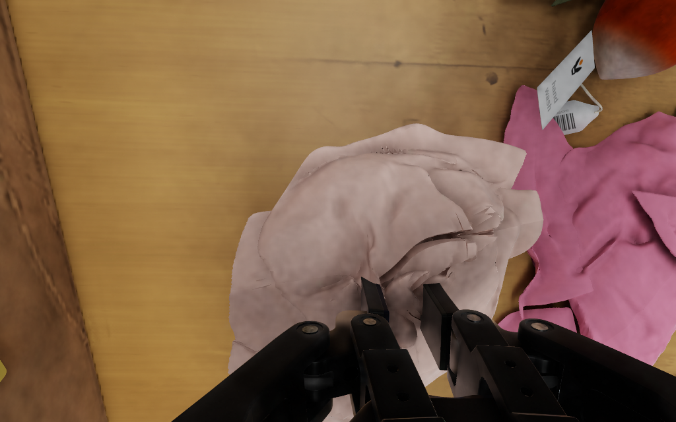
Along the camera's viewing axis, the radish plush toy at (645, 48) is 24.0cm out.
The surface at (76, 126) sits 28.5cm from the camera.
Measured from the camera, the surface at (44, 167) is 28.7cm away.
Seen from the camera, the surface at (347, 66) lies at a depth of 28.2cm.
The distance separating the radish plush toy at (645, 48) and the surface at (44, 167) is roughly 41.1cm.
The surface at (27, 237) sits 26.5cm from the camera.
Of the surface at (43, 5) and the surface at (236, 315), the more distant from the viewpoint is the surface at (43, 5).
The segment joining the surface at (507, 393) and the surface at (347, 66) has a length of 24.5cm.
